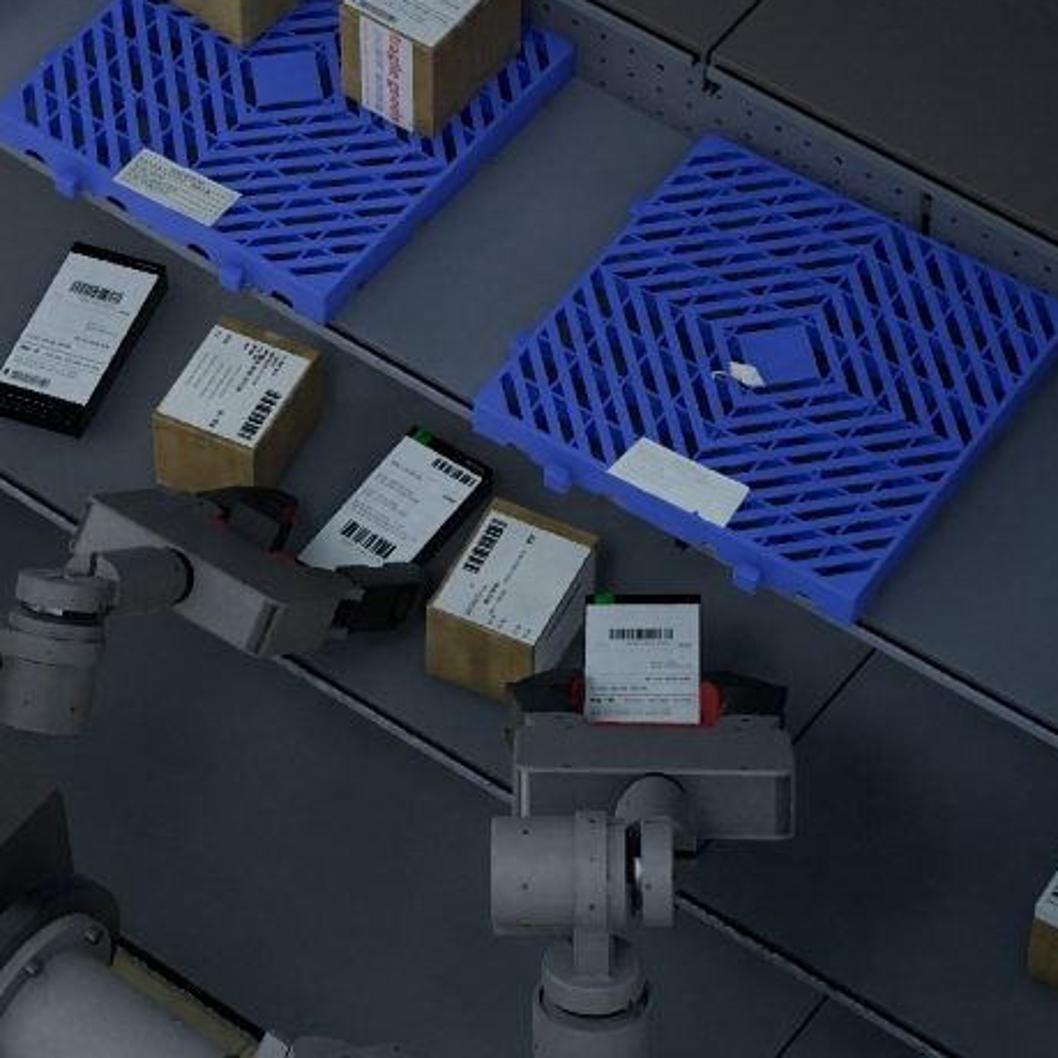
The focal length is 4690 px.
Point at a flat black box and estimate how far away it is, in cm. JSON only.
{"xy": [70, 383], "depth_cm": 377.3}
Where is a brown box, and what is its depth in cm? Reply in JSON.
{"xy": [503, 595], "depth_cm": 354.6}
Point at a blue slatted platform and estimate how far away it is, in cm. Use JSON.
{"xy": [187, 220], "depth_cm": 327.0}
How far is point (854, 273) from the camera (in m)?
3.214
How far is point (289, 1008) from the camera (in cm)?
396.4
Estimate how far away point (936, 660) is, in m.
3.041
